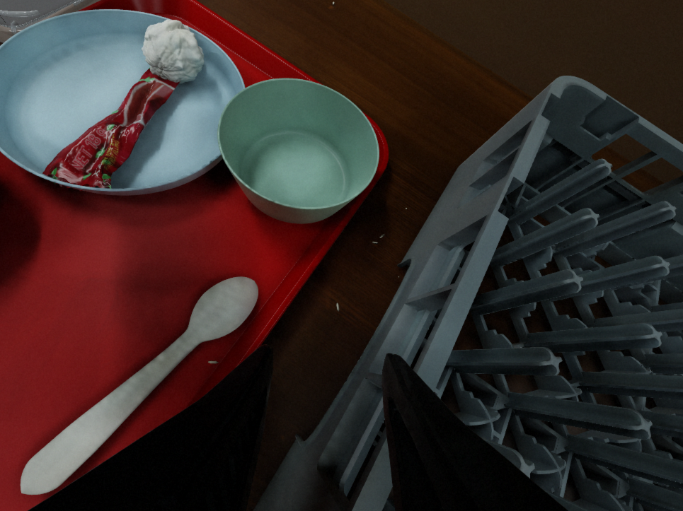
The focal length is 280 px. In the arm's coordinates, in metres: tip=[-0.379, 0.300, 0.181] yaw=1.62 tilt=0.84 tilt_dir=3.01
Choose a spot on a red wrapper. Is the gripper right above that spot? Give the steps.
Red wrapper: at (150, 92)
Going straight down, the gripper lands at: (293, 364)
Gap right in the image ≈ -0.141 m
Gap up in the image ≈ 0.204 m
Image right, in the arm's axes = (cos(yaw), sin(yaw)) = (cos(1.62), sin(1.62)) = (-0.049, 0.999)
Image up, in the arm's axes = (-sin(yaw), cos(yaw)) = (-0.999, -0.049)
Move = gap right · image right + gap up · image up = -0.141 · (-0.049, 0.999) + 0.204 · (-0.999, -0.049) = (-0.197, -0.151) m
New position = tip + move = (-0.379, 0.300) + (-0.197, -0.151) = (-0.576, 0.149) m
Distance to move = √((-0.197)² + (-0.151)²) = 0.248 m
Lined up (within 0.02 m)? 0.248 ≥ 0.02, so no
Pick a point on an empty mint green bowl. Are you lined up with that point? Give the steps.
Empty mint green bowl: at (315, 167)
Going straight down, the gripper lands at: (293, 364)
Gap right in the image ≈ 0.002 m
Gap up in the image ≈ 0.170 m
Image right, in the arm's axes = (cos(yaw), sin(yaw)) = (cos(1.62), sin(1.62)) = (-0.049, 0.999)
Image up, in the arm's axes = (-sin(yaw), cos(yaw)) = (-0.999, -0.049)
Move = gap right · image right + gap up · image up = 0.002 · (-0.049, 0.999) + 0.170 · (-0.999, -0.049) = (-0.170, -0.006) m
New position = tip + move = (-0.379, 0.300) + (-0.170, -0.006) = (-0.549, 0.294) m
Distance to move = √((-0.170)² + (-0.006)²) = 0.170 m
Lined up (within 0.02 m)? 0.170 ≥ 0.02, so no
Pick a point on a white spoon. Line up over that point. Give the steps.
White spoon: at (224, 299)
Going straight down, the gripper lands at: (293, 364)
Gap right in the image ≈ -0.053 m
Gap up in the image ≈ 0.038 m
Image right, in the arm's axes = (cos(yaw), sin(yaw)) = (cos(1.62), sin(1.62)) = (-0.049, 0.999)
Image up, in the arm's axes = (-sin(yaw), cos(yaw)) = (-0.999, -0.049)
Move = gap right · image right + gap up · image up = -0.053 · (-0.049, 0.999) + 0.038 · (-0.999, -0.049) = (-0.035, -0.055) m
New position = tip + move = (-0.379, 0.300) + (-0.035, -0.055) = (-0.414, 0.245) m
Distance to move = √((-0.035)² + (-0.055)²) = 0.065 m
Lined up to begin with (within 0.02 m)? 0.065 ≥ 0.02, so no
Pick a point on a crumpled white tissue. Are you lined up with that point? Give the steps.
Crumpled white tissue: at (163, 49)
Going straight down, the gripper lands at: (293, 364)
Gap right in the image ≈ -0.133 m
Gap up in the image ≈ 0.233 m
Image right, in the arm's axes = (cos(yaw), sin(yaw)) = (cos(1.62), sin(1.62)) = (-0.049, 0.999)
Image up, in the arm's axes = (-sin(yaw), cos(yaw)) = (-0.999, -0.049)
Move = gap right · image right + gap up · image up = -0.133 · (-0.049, 0.999) + 0.233 · (-0.999, -0.049) = (-0.226, -0.144) m
New position = tip + move = (-0.379, 0.300) + (-0.226, -0.144) = (-0.605, 0.156) m
Distance to move = √((-0.226)² + (-0.144)²) = 0.268 m
Lined up (within 0.02 m)? 0.268 ≥ 0.02, so no
